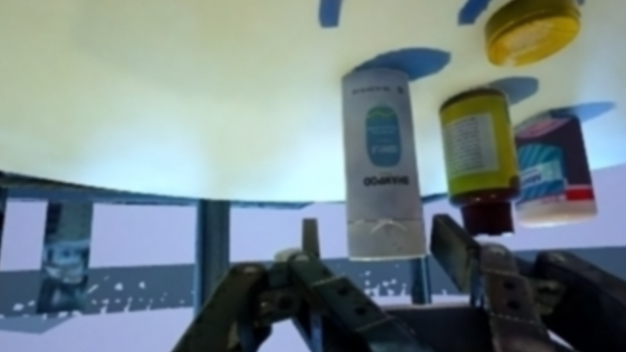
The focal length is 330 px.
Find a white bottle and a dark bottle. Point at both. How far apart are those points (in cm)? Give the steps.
White bottle: pixel (394, 185), depth ≈ 19.4 cm
Dark bottle: pixel (464, 137), depth ≈ 23.5 cm
Gap in the image plane ≈ 7.0 cm
Depth gap = 23.5 - 19.4 = 4.1 cm
Total distance = √(gap in the image plane² + depth gap²) = √(7.0² + 4.1²) = 8.1 cm
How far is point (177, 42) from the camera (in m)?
0.176
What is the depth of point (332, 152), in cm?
36.9
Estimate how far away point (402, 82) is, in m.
0.208
